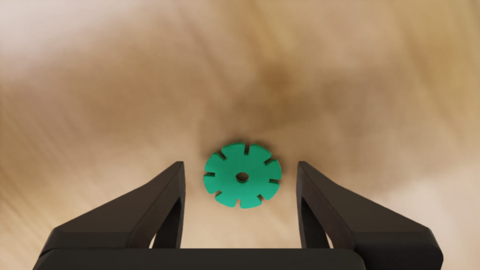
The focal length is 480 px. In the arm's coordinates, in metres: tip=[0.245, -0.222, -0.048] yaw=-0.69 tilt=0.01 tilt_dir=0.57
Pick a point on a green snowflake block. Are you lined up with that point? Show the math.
Green snowflake block: at (236, 150)
Spot straight below the gripper: (240, 154)
Offset right in the picture ~ -0.002 m
Offset up in the picture ~ 0.002 m
Picture right, in the arm's axes = (cos(yaw), sin(yaw)) = (cos(-0.69), sin(-0.69)) = (0.771, -0.637)
Picture up, in the arm's axes = (-sin(yaw), cos(yaw)) = (0.637, 0.771)
Move = offset right * picture right + offset up * picture up = -0.002 * (0.771, -0.637) + 0.002 * (0.637, 0.771) = (0.000, 0.003) m
Goal = tip + move = (0.245, -0.222) + (0.000, 0.003) = (0.245, -0.219) m
Length of the move = sqrt(0.000**2 + 0.003**2) = 0.003 m
Lined up (within 0.02 m)? 0.003 < 0.02, so yes
